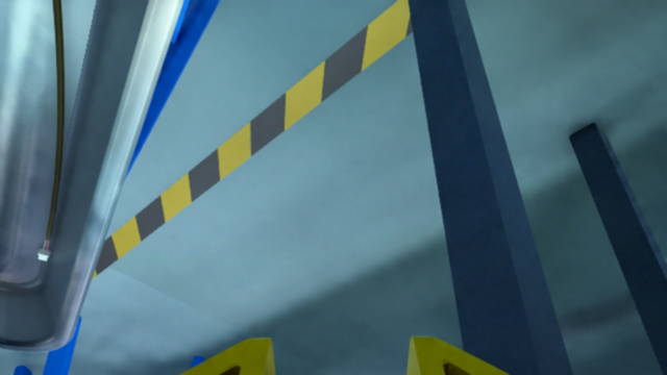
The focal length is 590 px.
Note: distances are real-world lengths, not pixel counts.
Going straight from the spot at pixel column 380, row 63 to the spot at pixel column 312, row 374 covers 932mm.
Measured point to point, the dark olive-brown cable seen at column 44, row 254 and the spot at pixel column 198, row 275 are 819mm apart.
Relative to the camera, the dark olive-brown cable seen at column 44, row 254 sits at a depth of 366mm.
